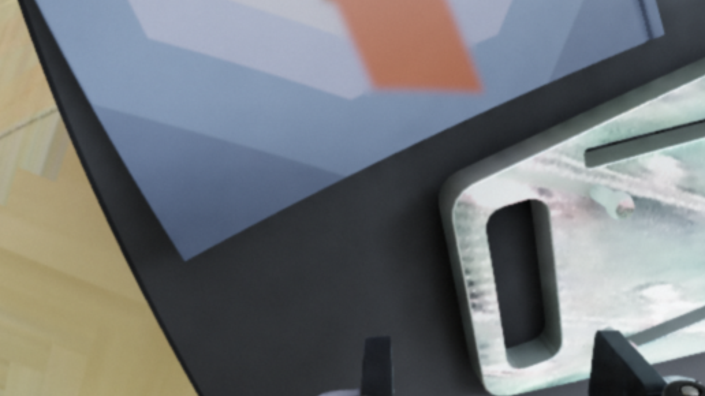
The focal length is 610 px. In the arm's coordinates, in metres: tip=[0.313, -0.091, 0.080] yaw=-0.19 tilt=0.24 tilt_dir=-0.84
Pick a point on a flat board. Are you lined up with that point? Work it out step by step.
Flat board: pixel (610, 239)
Going straight down, the gripper lands at: (398, 221)
Offset right in the image ≈ 0.099 m
Offset up in the image ≈ -0.010 m
Image right, in the arm's axes = (cos(yaw), sin(yaw)) = (cos(-0.19), sin(-0.19)) = (0.982, -0.189)
Image up, in the arm's axes = (-sin(yaw), cos(yaw)) = (0.189, 0.982)
Move = offset right × image right + offset up × image up = 0.099 × (0.982, -0.189) + (-0.010) × (0.189, 0.982) = (0.095, -0.029) m
New position = tip + move = (0.313, -0.091) + (0.095, -0.029) = (0.408, -0.120) m
Distance to move = √(0.095² + (-0.029)²) = 0.099 m
Lined up (within 0.02 m)? 0.099 ≥ 0.02, so no
